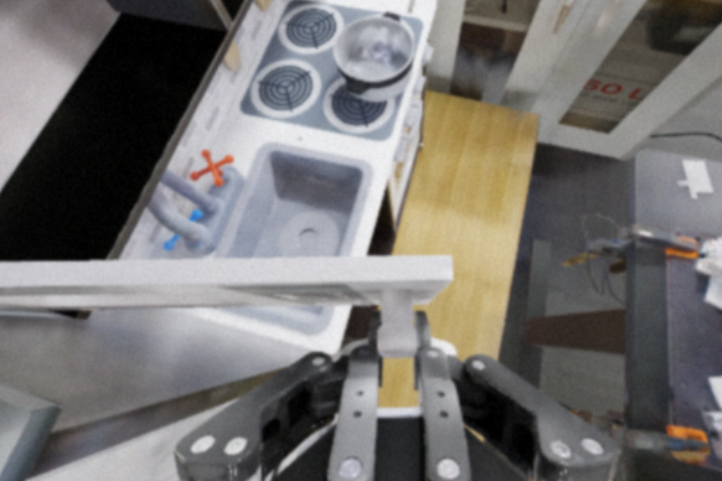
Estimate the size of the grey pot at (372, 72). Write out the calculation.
Physical size ≈ 13.4 cm
Opposite edges: (362, 17), (390, 99)
Size in pixels = √((390 - 362)² + (99 - 17)²) = 87 px
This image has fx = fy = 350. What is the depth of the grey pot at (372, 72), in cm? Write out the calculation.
Depth = focal length · physical size / size in pixels = 350 · 13.4 / 87 = 53.9 cm
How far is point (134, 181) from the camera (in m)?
0.299
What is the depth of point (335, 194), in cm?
58.9
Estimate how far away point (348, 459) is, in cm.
9.4
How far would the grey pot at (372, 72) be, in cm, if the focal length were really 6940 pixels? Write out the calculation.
Depth = focal length · physical size / size in pixels = 6940 · 13.4 / 87 = 1068.9 cm
